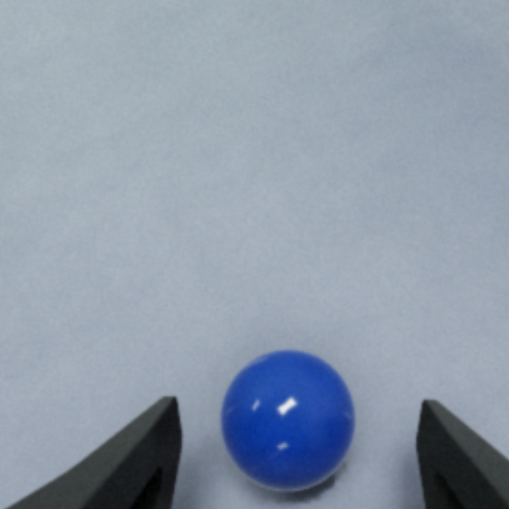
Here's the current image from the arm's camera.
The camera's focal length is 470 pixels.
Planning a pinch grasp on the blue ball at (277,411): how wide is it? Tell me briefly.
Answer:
Best guess: 3.3 centimeters.
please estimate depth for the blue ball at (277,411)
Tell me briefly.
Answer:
10.4 centimeters or so.
